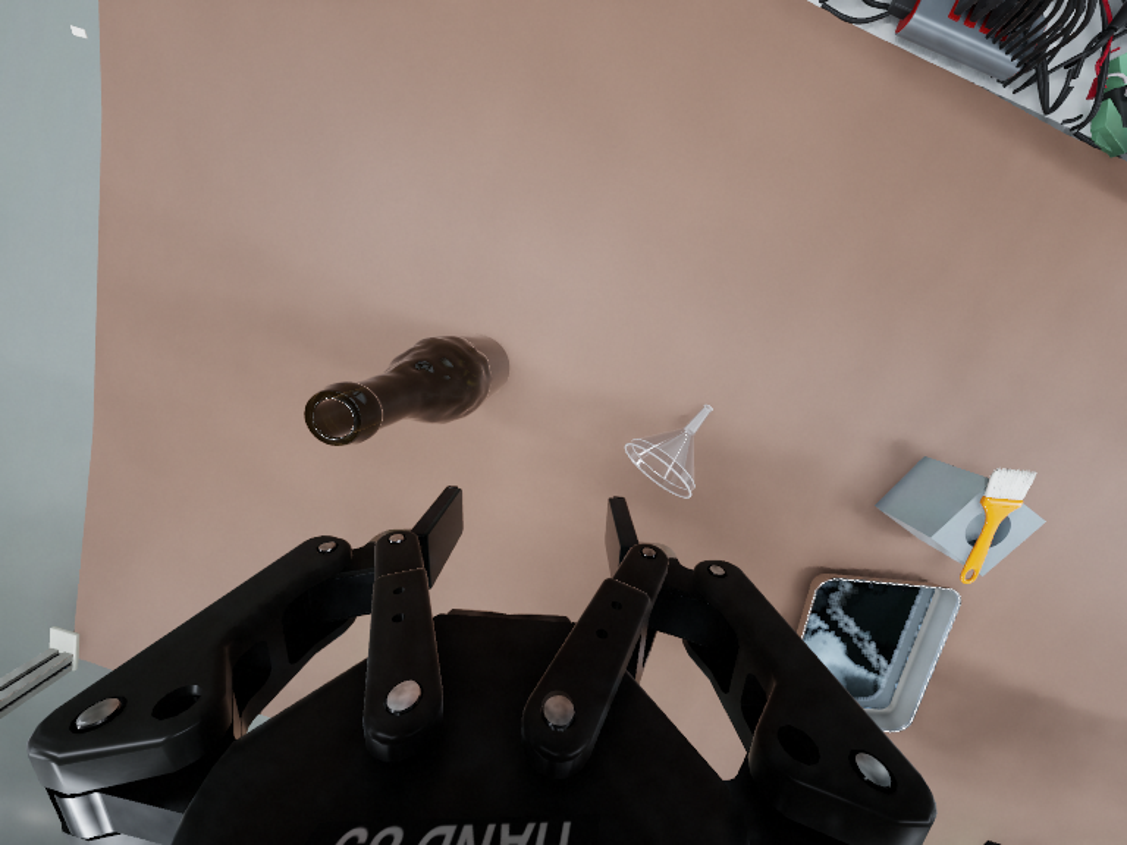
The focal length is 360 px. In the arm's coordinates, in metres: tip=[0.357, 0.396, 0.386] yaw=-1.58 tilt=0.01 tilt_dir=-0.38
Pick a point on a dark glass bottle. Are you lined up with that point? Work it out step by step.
Dark glass bottle: pixel (411, 393)
Where the gripper would land: (559, 393)
Gap right in the picture ≈ -0.087 m
Gap up in the picture ≈ 0.033 m
Picture right, in the arm's axes = (cos(yaw), sin(yaw)) = (cos(-1.58), sin(-1.58)) = (-0.009, -1.000)
Picture up, in the arm's axes = (-sin(yaw), cos(yaw)) = (1.000, -0.009)
Move = gap right * picture right + gap up * picture up = -0.087 * (-0.009, -1.000) + 0.033 * (1.000, -0.009) = (0.034, 0.087) m
New position = tip + move = (0.357, 0.396) + (0.034, 0.087) = (0.391, 0.483) m
Length of the move = sqrt(0.034^2 + 0.087^2) = 0.093 m
Lined up (within 0.02 m)? 0.093 >= 0.02, so no
